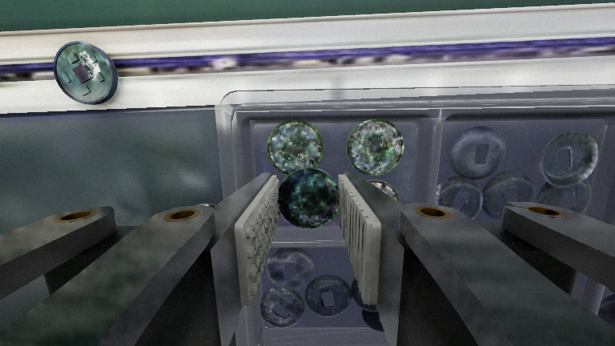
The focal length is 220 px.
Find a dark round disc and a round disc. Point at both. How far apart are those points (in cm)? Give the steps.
Dark round disc: at (505, 181), depth ≈ 11.6 cm
Round disc: at (275, 270), depth ≈ 12.7 cm
Offset in the image plane ≈ 13.2 cm
Depth offset = 12.7 - 11.6 = 1.1 cm
Distance = sqrt(offset in the image plane^2 + depth offset^2) = sqrt(13.2^2 + 1.1^2) = 13.2 cm
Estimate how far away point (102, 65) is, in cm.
10.7
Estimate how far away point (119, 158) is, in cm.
12.1
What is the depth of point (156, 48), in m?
0.109
